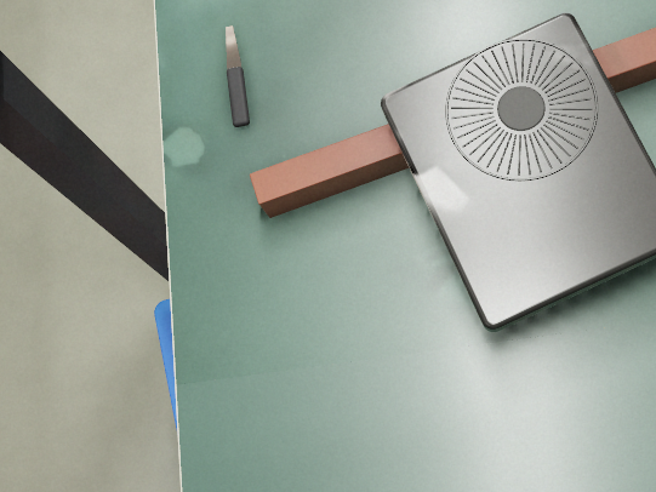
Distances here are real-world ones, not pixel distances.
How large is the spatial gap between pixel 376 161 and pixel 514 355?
171 mm

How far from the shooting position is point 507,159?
88.1 centimetres

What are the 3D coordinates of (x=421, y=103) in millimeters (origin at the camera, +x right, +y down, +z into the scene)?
(67, -102, 904)

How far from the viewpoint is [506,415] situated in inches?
34.84

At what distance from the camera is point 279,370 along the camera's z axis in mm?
923

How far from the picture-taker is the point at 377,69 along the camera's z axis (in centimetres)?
97.5

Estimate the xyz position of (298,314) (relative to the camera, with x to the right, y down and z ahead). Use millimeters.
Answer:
(-21, 50, 932)

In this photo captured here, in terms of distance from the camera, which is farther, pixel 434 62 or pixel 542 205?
pixel 434 62

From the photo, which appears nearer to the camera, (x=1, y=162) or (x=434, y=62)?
(x=434, y=62)

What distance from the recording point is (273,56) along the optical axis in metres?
0.994

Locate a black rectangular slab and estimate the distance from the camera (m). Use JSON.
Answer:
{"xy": [542, 215], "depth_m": 0.865}

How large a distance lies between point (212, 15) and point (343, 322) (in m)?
0.274

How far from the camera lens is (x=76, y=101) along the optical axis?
1.848 metres

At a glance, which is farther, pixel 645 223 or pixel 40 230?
pixel 40 230

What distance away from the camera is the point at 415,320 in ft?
3.003

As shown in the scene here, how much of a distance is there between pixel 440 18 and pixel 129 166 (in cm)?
90.7

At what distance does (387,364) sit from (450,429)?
6.5 cm

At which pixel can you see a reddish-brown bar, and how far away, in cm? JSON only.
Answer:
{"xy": [284, 183], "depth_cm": 92.2}

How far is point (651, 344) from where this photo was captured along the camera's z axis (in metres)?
0.880
